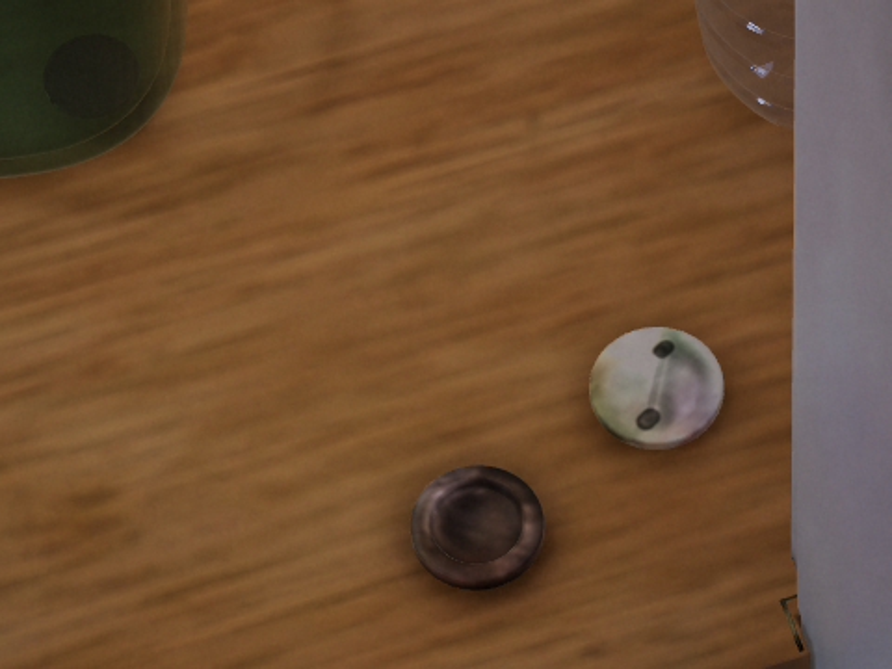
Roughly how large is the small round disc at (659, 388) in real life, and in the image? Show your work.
Actual span ≈ 2.8 cm
Opposite edges: (589, 388), (724, 388)
Apparent span = 724 - 589 = 135 px
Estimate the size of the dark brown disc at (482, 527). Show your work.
Actual span ≈ 2.7 cm
Opposite edges: (411, 527), (544, 527)
Apparent span = 544 - 411 = 133 px
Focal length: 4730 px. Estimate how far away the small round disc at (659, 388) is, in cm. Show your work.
Distance = focal length · actual span / apparent span = 4730 · 2.8 / 135 = 98.1 cm
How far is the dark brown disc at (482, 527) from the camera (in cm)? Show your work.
Distance = focal length · actual span / apparent span = 4730 · 2.7 / 133 = 96.0 cm
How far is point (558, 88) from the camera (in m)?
1.028
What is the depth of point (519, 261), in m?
1.007
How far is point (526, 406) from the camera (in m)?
0.989
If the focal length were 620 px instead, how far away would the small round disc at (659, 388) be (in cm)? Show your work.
Distance = focal length · actual span / apparent span = 620 · 2.8 / 135 = 12.9 cm
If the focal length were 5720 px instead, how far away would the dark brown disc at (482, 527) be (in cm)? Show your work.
Distance = focal length · actual span / apparent span = 5720 · 2.7 / 133 = 116.1 cm
